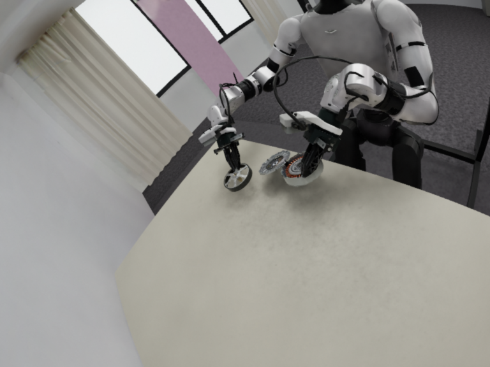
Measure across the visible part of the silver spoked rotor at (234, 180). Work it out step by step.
True span ≈ 8.3 cm
Opposite edges: (227, 188), (249, 166)
Apparent span = √((249 - 227)² + (188 - 166)²) = 31 px
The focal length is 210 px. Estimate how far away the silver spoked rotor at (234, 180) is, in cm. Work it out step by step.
Distance = focal length · true span / apparent span = 210 · 8.3 / 31 = 56.2 cm
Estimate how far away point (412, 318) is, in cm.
22.3
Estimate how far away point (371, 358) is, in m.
0.22
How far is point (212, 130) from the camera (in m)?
0.50
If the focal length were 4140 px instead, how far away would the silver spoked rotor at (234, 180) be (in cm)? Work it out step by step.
Distance = focal length · true span / apparent span = 4140 · 8.3 / 31 = 1108.5 cm
